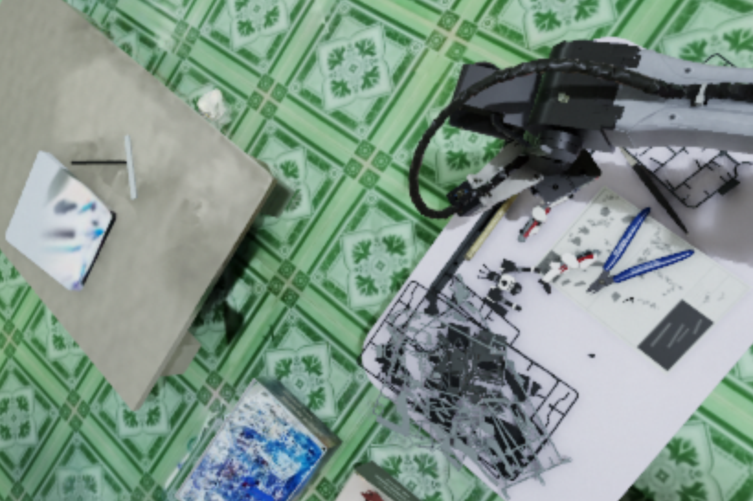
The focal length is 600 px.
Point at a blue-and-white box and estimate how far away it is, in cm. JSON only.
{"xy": [243, 459], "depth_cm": 121.3}
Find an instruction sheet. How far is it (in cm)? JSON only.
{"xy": [647, 325], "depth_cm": 76.4}
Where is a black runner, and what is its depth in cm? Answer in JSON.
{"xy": [498, 311], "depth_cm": 83.4}
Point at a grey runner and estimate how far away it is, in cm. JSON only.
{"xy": [401, 400], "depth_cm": 84.4}
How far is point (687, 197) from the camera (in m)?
0.76
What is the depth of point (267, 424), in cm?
120.3
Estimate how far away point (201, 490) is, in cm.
123.8
